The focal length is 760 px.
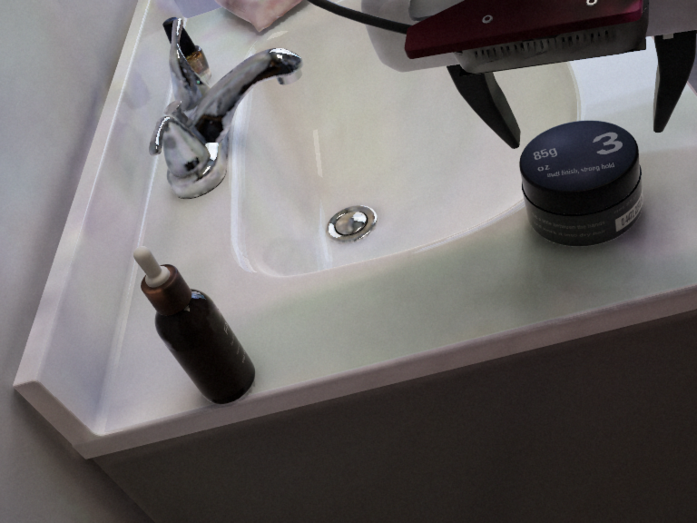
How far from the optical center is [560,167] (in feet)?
1.542

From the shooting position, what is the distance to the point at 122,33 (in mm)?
796

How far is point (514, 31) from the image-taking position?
33.4 centimetres

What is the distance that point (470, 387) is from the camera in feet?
1.601

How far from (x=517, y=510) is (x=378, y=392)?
0.188 meters

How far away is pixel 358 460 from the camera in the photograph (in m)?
0.535

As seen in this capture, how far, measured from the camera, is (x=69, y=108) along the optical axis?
63.1 centimetres

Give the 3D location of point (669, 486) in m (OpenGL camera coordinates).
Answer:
(0.244, -0.171, -0.580)

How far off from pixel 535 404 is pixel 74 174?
394 mm

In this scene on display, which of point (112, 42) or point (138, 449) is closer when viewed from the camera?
point (138, 449)

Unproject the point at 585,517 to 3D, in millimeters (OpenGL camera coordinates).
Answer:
(188, -202, -603)

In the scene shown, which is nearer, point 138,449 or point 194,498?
point 138,449

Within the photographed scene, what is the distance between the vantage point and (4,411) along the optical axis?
0.445 metres

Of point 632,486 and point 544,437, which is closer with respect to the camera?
point 544,437

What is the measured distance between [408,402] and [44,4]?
0.448 metres

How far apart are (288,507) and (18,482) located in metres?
0.202

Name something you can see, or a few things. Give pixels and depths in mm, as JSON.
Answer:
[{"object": "brown dropper bottle", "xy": [194, 326], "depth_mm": 435}, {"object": "sink drain stopper", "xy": [355, 222], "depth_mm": 773}, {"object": "black round jar", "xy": [615, 216], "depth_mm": 464}, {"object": "faucet handle", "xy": [191, 159], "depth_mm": 642}]

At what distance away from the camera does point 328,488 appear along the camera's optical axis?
55.6 cm
